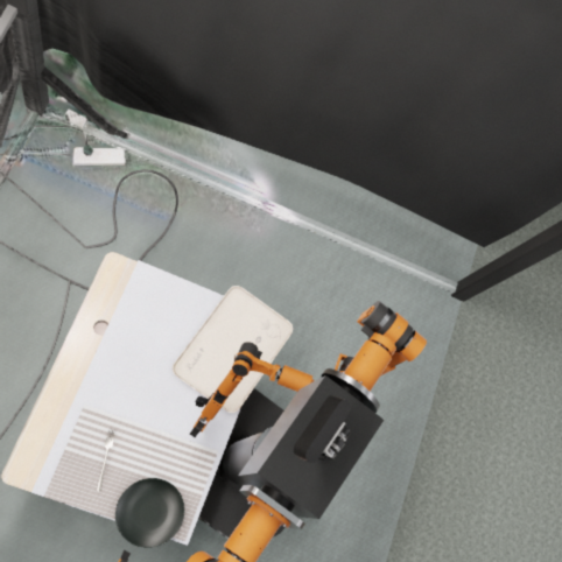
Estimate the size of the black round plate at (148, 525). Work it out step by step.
Real size: about 20.8 cm
Edge pixels: (150, 478), (150, 548)
Size in pixels = 548 - 478 = 70 px
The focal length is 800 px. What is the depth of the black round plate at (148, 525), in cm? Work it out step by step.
Distance from the camera = focal length * real size / size in pixels = 800 * 20.8 / 70 = 237.7 cm
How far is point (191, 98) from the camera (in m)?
3.094
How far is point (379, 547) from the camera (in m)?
3.325
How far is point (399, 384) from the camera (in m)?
3.525
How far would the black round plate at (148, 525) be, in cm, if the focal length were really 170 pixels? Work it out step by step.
Distance from the camera = focal length * real size / size in pixels = 170 * 20.8 / 70 = 50.5 cm
